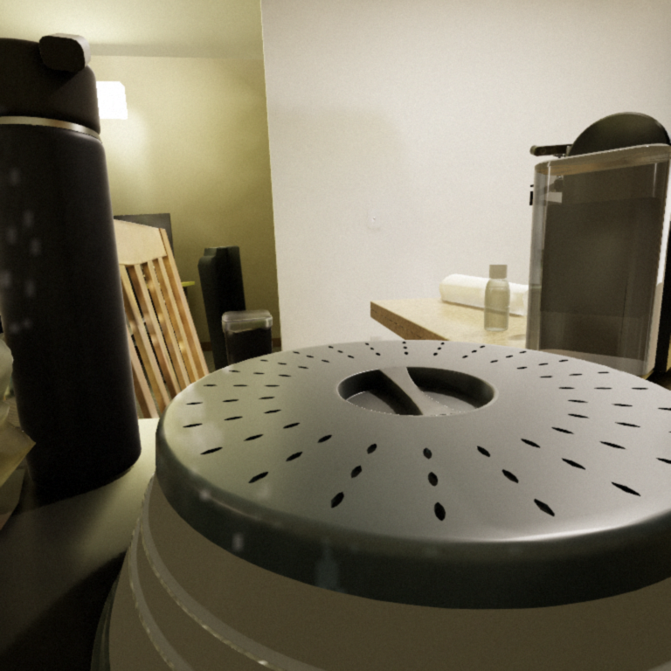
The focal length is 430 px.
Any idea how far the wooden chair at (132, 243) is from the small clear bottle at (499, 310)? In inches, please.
~23.8 inches
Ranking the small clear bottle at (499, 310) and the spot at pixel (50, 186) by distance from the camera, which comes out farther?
the small clear bottle at (499, 310)
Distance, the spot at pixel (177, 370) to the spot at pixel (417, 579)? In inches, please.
~32.2 inches
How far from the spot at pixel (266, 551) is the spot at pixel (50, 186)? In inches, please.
~9.4 inches
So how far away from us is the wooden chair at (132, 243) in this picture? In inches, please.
~29.2 inches
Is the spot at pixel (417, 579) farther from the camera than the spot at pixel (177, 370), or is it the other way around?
the spot at pixel (177, 370)
